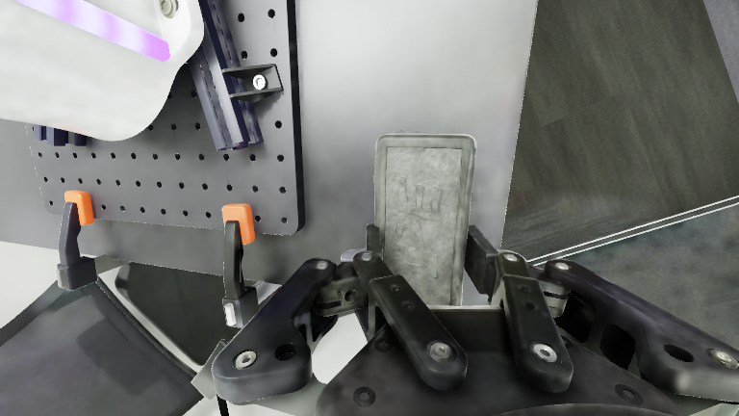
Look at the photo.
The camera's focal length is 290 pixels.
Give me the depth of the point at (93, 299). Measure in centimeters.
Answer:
98.1 cm.
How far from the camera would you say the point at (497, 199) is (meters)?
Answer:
0.207 m.
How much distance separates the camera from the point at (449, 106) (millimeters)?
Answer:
203 mm.
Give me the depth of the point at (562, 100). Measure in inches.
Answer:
39.5 in.
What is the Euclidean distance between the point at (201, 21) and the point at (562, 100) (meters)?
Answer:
1.148 m.
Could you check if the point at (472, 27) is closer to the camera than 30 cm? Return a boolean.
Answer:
True
